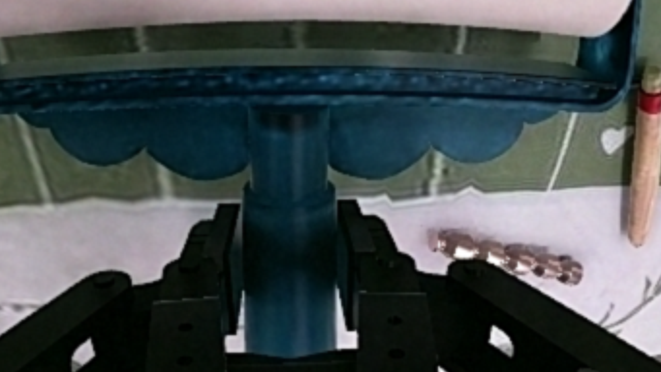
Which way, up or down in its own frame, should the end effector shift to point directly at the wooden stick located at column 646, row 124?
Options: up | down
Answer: up
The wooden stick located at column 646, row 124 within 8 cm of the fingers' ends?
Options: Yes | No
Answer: No
